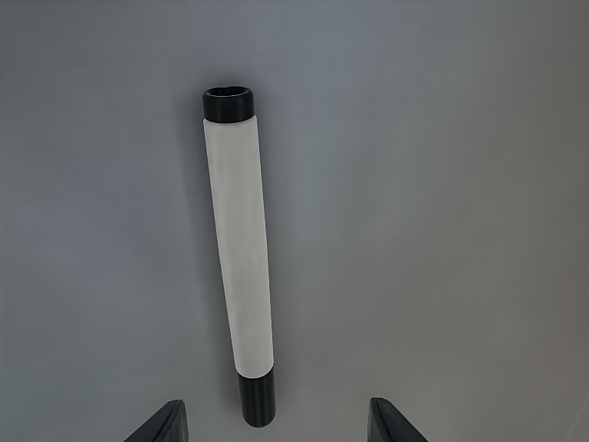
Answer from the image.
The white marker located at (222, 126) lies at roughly 8.0 centimetres from the camera.
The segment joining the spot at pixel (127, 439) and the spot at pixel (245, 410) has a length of 5.4 centimetres.
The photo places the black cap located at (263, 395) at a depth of 12.0 centimetres.
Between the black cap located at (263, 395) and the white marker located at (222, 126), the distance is 7.8 centimetres.
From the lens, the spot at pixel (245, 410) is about 12.4 centimetres away.
